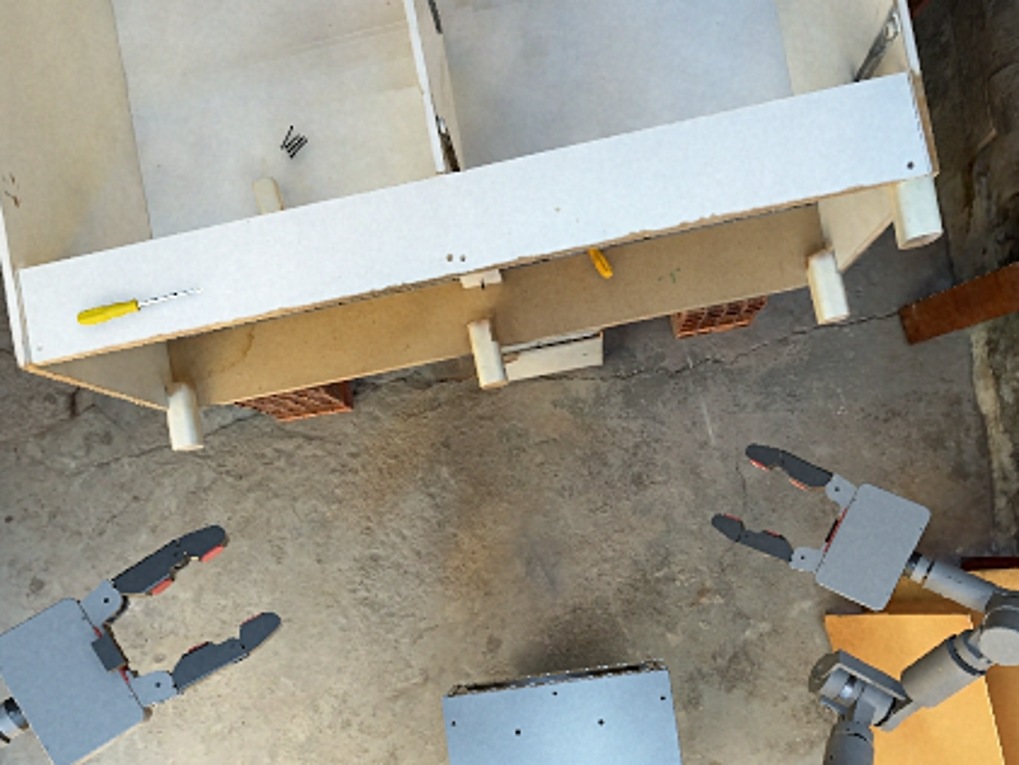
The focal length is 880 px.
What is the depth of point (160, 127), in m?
1.741
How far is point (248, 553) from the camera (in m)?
2.477
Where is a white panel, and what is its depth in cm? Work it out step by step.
Position in the image: (845, 131)
Opposite edges: (26, 318), (917, 124)
Apparent span = √((917 - 26)² + (318 - 124)²) = 912 px
True span ≈ 124.4 cm
Depth = focal length × true span / apparent span = 880 × 124.4 / 912 = 120.0 cm
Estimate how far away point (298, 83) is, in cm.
172.2
